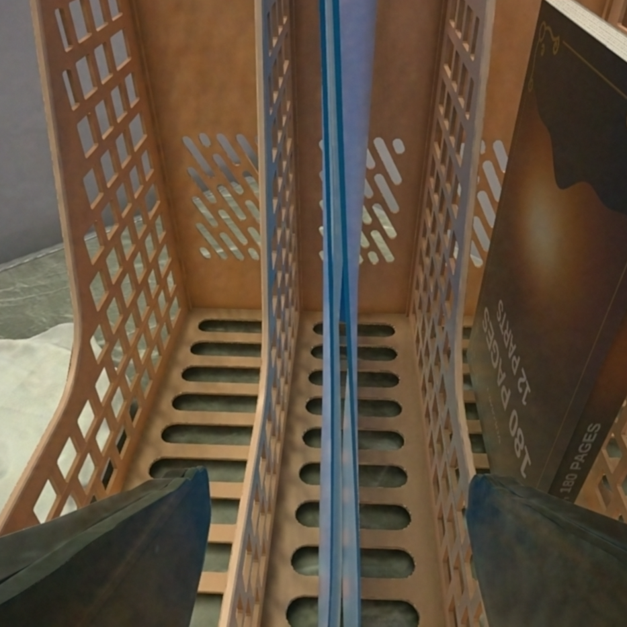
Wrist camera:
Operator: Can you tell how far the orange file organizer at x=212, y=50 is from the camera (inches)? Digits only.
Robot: 11.7
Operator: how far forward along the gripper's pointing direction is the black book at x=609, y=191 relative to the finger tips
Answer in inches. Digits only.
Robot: 3.8
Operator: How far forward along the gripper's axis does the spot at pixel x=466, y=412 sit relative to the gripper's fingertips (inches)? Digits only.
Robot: 7.1
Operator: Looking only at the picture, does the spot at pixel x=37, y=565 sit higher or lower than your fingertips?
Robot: lower
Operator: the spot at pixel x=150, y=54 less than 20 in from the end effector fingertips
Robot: yes
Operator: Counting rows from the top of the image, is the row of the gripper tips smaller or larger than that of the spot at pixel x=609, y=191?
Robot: larger
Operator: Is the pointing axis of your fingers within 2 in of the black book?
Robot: no
